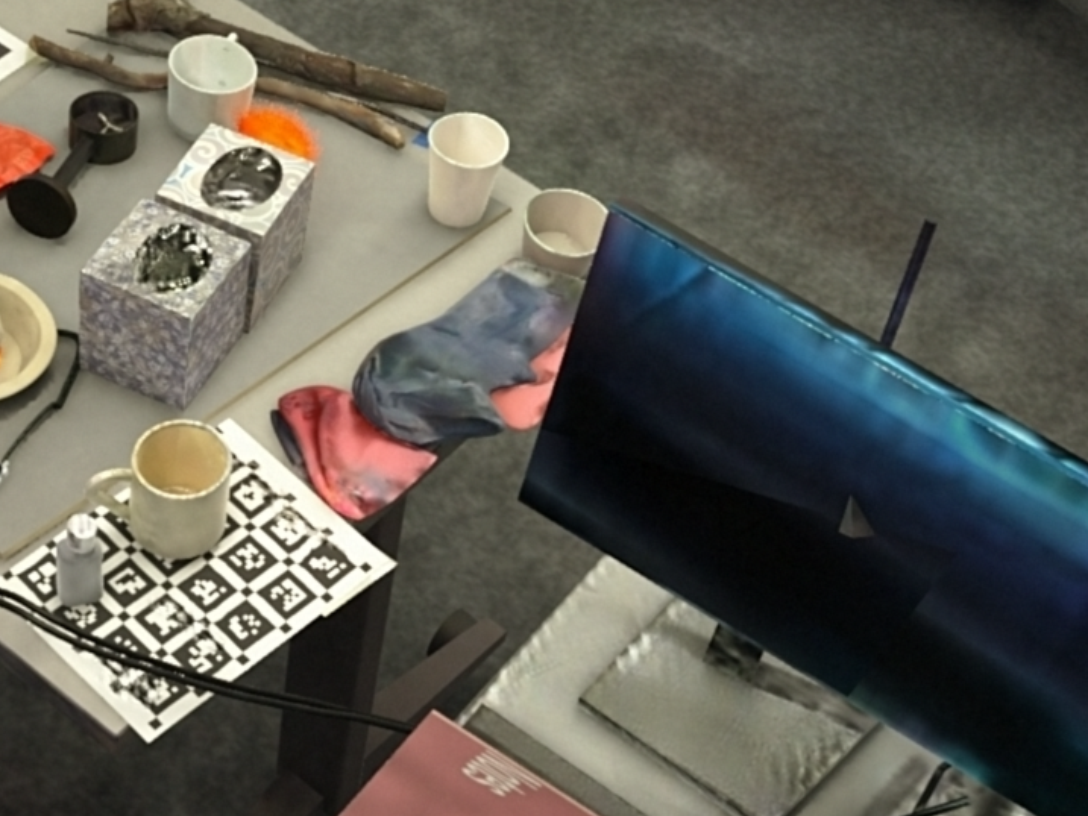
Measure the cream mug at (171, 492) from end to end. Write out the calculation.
Real span ≈ 11.8 cm
Edges: (132, 532), (224, 440)
Apparent span = √((224 − 132)² + (532 − 440)²) = 130 px
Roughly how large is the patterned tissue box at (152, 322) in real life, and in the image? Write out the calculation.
Real span ≈ 16.9 cm
Edges: (124, 387), (198, 220)
Apparent span = √((198 − 124)² + (387 − 220)²) = 183 px
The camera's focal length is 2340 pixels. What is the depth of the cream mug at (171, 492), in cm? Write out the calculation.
Distance from the camera = focal length × real span ÷ apparent span = 2340 × 11.8 ÷ 130 = 212.4 cm
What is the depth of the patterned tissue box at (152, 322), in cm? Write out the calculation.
Distance from the camera = focal length × real span ÷ apparent span = 2340 × 16.9 ÷ 183 = 216.1 cm
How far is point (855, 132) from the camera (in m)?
3.593
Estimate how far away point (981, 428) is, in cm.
158.6
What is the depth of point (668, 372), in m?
1.733
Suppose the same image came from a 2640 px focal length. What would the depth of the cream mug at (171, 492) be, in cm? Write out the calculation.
Distance from the camera = focal length × real span ÷ apparent span = 2640 × 11.8 ÷ 130 = 239.6 cm
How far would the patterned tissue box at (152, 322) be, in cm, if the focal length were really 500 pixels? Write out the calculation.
Distance from the camera = focal length × real span ÷ apparent span = 500 × 16.9 ÷ 183 = 46.2 cm
